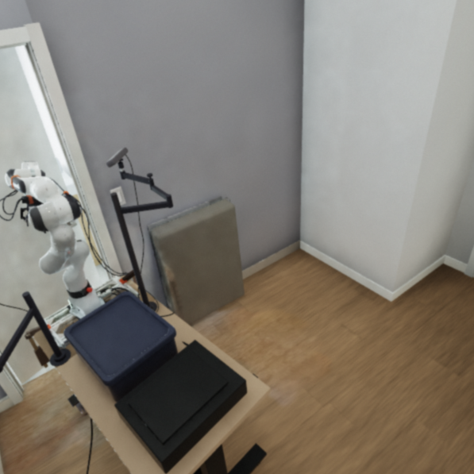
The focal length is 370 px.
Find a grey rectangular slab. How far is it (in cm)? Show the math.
Location: (188, 272)
Edge pixels: (161, 273), (239, 252)
Apparent span = sqrt((239 - 161)^2 + (273 - 252)^2) = 81 px
True span: about 62.6 cm
Distance from the camera = focal length * true span / apparent span = 370 * 62.6 / 81 = 286.0 cm
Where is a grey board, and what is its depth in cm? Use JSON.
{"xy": [183, 213], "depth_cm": 258.0}
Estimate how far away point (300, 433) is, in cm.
212.5
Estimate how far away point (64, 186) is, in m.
2.42
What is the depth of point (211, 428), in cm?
145.1
